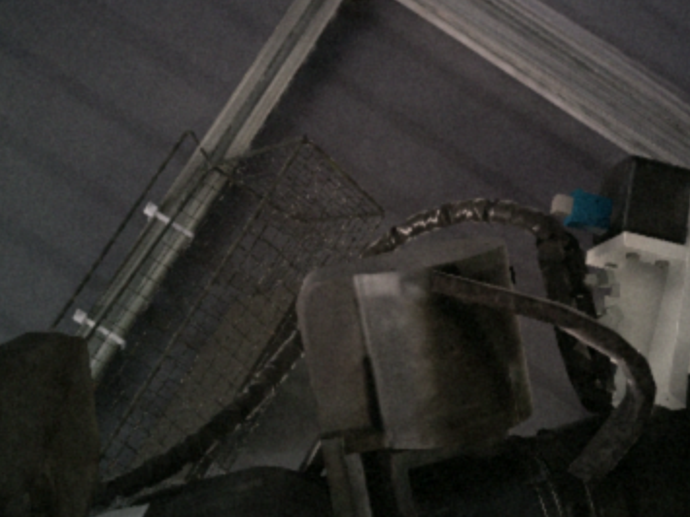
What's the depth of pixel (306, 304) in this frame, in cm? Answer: The depth is 37.8 cm.
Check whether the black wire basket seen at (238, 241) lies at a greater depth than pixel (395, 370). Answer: yes
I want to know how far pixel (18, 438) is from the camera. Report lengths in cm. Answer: I'd estimate 7.8 cm.
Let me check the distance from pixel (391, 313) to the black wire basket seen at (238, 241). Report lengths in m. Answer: About 0.344 m.
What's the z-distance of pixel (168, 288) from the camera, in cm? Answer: 85.9 cm.
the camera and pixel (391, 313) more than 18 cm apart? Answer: yes
